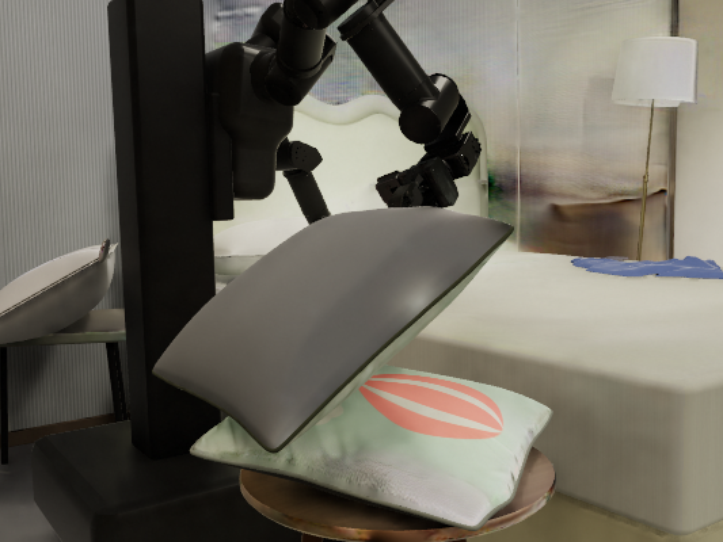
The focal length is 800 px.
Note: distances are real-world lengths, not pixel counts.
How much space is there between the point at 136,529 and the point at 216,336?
57.9 centimetres

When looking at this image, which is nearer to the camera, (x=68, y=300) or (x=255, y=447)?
(x=255, y=447)

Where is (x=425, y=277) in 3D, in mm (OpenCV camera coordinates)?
(79, 8, 997)

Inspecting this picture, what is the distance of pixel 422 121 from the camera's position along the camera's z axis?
4.369ft

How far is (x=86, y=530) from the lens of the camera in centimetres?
144.7

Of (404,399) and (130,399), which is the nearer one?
(404,399)

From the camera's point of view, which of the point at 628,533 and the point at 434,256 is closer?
the point at 434,256

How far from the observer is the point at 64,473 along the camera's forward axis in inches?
63.98

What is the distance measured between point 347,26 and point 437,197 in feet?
1.02

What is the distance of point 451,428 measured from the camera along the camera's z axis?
1047mm

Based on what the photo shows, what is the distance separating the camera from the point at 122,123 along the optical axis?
1650 millimetres

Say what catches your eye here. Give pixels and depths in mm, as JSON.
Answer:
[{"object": "light grey pillow", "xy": [72, 293], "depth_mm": 1979}, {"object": "cushion", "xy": [323, 319], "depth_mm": 959}]

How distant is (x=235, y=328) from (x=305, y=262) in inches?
5.07

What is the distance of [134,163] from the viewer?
5.277ft

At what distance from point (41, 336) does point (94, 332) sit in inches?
5.34

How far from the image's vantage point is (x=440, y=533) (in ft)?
3.09

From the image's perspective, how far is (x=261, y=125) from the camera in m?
1.69

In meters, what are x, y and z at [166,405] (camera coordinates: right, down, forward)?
(-0.411, 0.284, 1.671)
